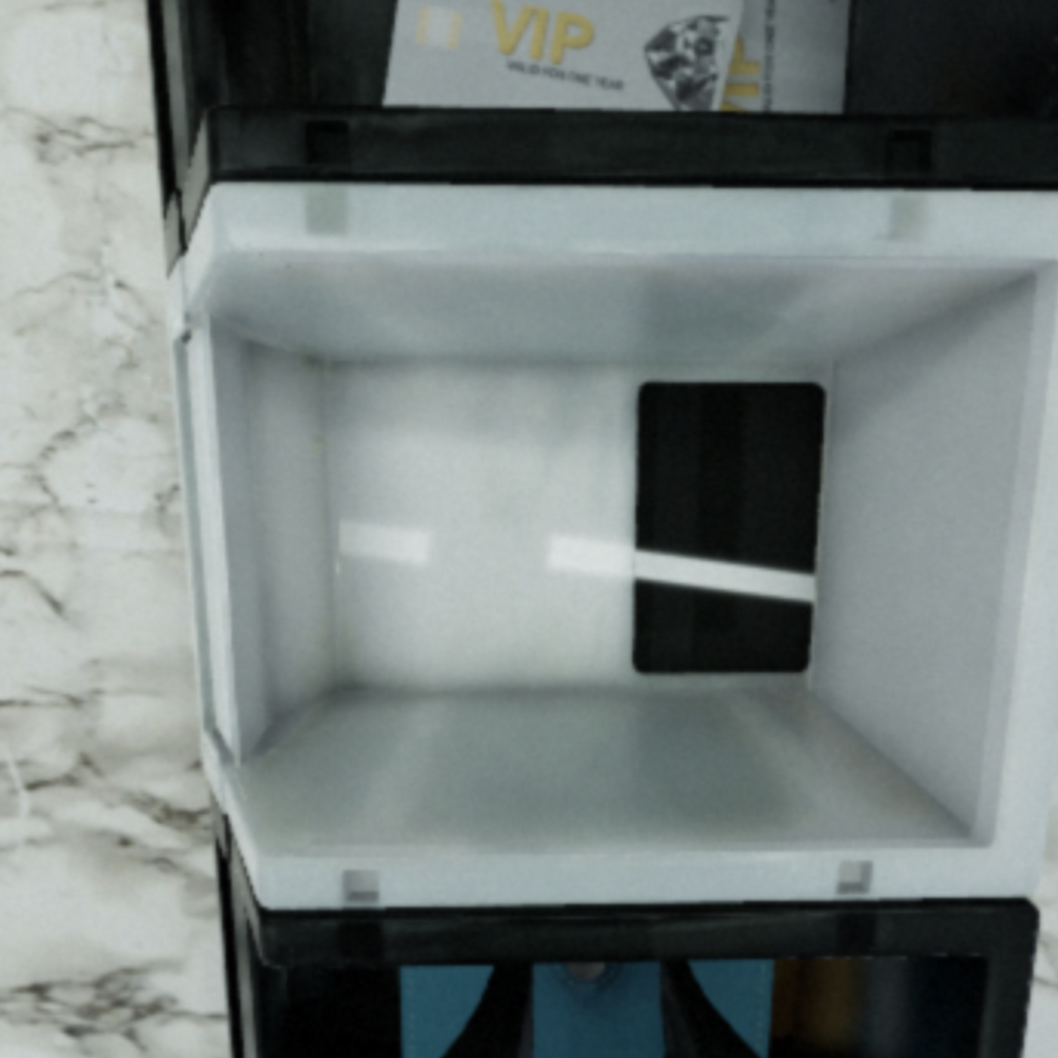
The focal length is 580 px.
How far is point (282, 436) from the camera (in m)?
0.153
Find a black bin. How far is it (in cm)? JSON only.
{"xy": [1044, 69], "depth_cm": 9.5}
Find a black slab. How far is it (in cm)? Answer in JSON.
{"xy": [698, 495], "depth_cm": 17.0}
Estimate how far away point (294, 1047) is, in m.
0.167
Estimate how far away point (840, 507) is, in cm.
16.2
